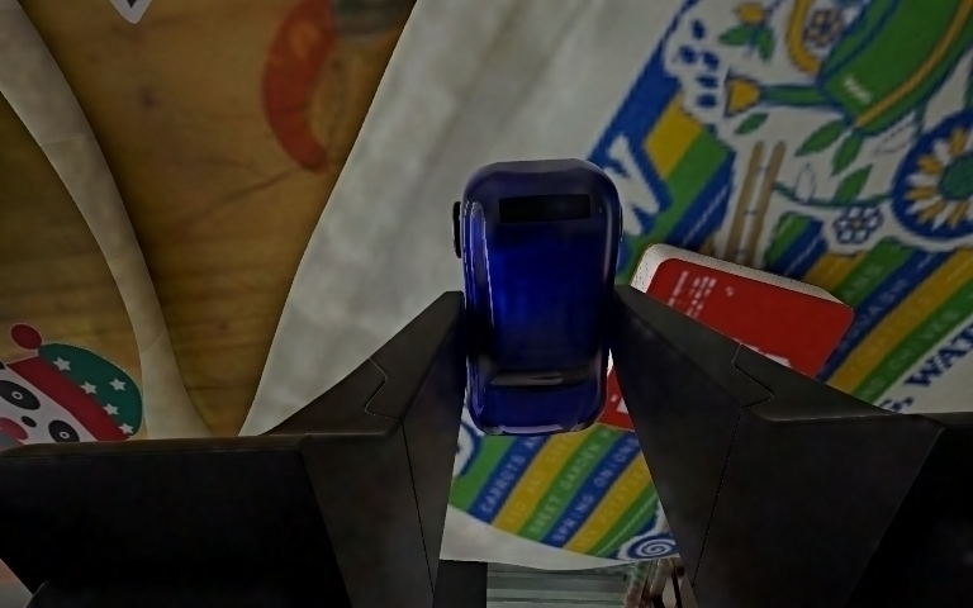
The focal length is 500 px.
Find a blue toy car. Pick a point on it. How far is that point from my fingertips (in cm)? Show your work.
Where the fingertips would meet: pixel (528, 310), depth ~ 11.1 cm
Blue toy car: pixel (516, 243), depth ~ 8.6 cm
Forward = object depth - fingertip depth = 8.6 - 11.1 = -2.5 cm
Right of the fingertips ~ -0.4 cm
Down from the fingertips ~ -1.2 cm
Straight-line distance = sqrt(forward**2 + right**2 + down**2) = sqrt((-2.5)**2 + (-0.4)**2 + (-1.2)**2) = 2.8 cm
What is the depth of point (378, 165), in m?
0.160
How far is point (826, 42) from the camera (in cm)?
14.4
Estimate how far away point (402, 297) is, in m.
0.183
